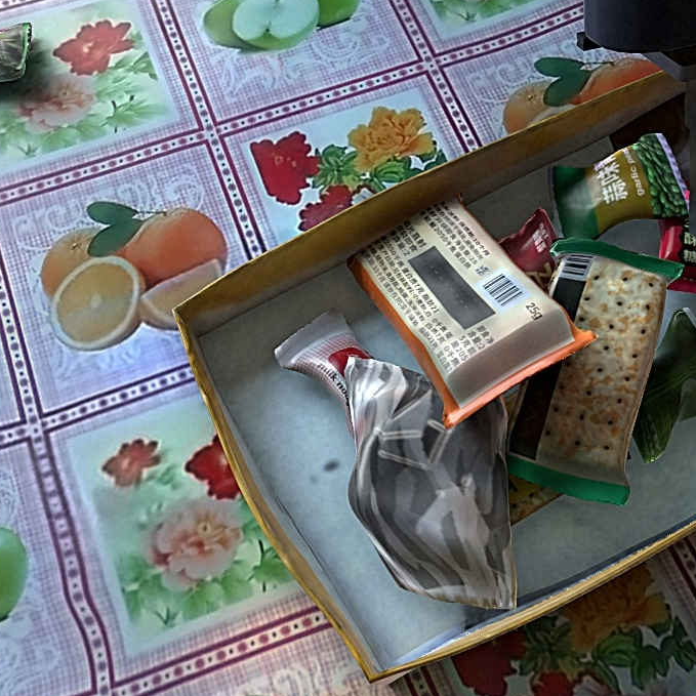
**whether the green wrapped pouch at 688,384 is farther from the viewer than the small clear packet at 8,65
Yes or no?**
no

**whether the orange white snack pack at 497,328 is farther from the viewer than the green pea snack pouch at 579,210
Yes or no?**
no

**whether the spot at 480,508 is farther from the viewer than the spot at 606,206
Yes or no?**
no

**whether the red white small pack at 304,355 is farther from the viewer than the spot at 448,39
Yes or no?**
no

**whether the spot at 605,237 is farther from the viewer than the spot at 553,419
Yes or no?**
yes

**What's the camera's distance to the silver foil pack at 407,498? Tell me briefly.**
39.2 cm.

**What's the z-distance of the spot at 431,414 from the camera? Tell me briefly.**
The depth is 40.8 cm.

**How far from the camera would you say the spot at 365,637 is? Tell me briefly.**
About 40.5 cm from the camera.

